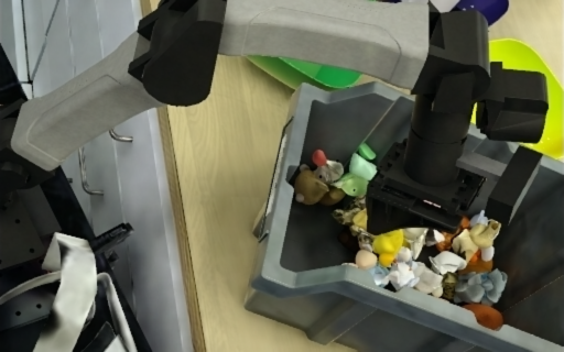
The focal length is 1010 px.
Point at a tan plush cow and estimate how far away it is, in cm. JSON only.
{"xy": [463, 242], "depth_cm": 123.8}
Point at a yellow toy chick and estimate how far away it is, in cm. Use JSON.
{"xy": [389, 244], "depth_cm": 108.1}
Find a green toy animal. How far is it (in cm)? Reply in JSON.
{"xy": [358, 186], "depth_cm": 122.5}
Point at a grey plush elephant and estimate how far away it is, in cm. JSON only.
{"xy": [489, 289], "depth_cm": 120.3}
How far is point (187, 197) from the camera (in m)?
1.190
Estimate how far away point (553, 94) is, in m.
1.451
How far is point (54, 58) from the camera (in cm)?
175.7
